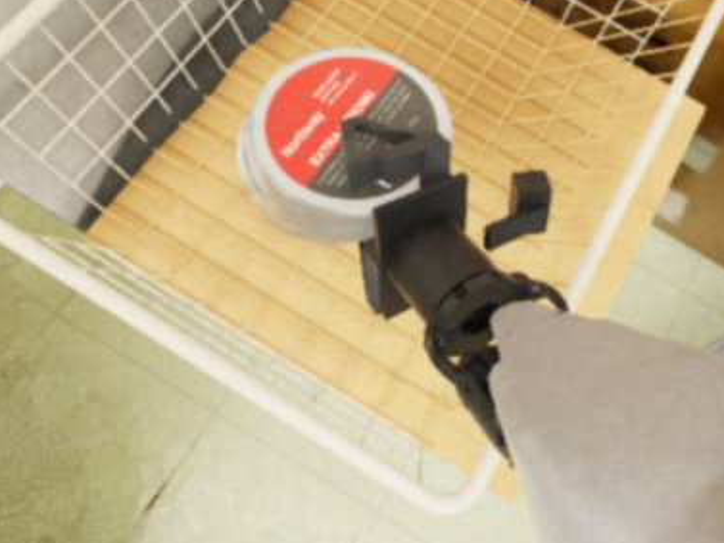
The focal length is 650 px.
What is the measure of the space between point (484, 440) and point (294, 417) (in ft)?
0.771

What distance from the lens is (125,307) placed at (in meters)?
0.436

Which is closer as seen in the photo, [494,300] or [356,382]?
[494,300]

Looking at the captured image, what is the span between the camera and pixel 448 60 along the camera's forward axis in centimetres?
68.1

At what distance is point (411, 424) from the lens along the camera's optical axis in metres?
0.592

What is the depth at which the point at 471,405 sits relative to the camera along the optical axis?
1.144 ft

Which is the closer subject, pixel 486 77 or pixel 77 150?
pixel 77 150

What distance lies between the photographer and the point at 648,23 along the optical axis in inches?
33.72

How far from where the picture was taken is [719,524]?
0.176 metres

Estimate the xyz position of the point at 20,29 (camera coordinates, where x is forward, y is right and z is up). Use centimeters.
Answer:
(48.6, -23.8, 17.2)

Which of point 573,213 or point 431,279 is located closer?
point 431,279

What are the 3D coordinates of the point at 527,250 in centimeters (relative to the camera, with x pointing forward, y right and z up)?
(63.4, 16.6, 2.1)

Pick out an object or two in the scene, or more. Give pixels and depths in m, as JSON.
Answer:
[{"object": "white wire basket", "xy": [16, 27], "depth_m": 0.485}]

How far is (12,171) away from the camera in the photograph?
56.7 centimetres

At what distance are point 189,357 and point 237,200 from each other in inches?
9.39

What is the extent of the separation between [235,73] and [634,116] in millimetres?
430

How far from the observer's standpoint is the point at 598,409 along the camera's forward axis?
239mm

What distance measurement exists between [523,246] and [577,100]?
0.605 feet
